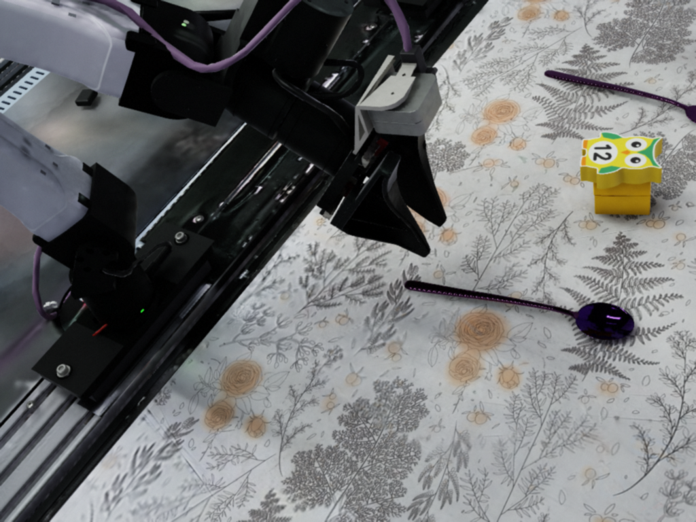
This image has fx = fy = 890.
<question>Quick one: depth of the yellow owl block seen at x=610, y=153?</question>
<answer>31.5 inches</answer>
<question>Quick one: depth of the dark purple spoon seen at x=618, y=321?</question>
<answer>30.0 inches</answer>
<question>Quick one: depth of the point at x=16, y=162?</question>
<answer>27.7 inches</answer>
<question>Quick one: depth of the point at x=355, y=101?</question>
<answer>40.7 inches</answer>
